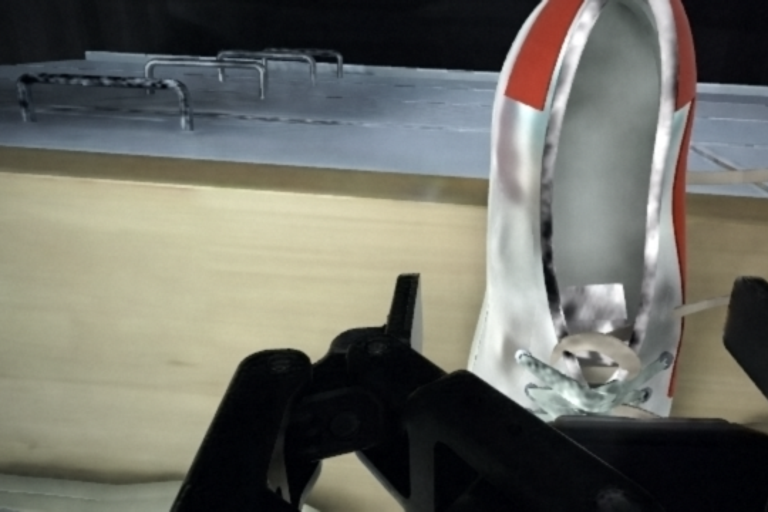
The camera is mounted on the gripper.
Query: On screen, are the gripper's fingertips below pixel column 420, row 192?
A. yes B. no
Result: A
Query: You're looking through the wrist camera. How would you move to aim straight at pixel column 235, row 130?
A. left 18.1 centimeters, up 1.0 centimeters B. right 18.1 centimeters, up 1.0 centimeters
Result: A
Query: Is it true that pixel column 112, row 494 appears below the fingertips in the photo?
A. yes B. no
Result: A
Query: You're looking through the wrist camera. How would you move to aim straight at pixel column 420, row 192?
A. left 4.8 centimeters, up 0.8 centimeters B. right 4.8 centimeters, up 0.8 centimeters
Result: A
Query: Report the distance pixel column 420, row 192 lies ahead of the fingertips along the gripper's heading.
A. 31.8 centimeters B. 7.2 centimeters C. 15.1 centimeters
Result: B
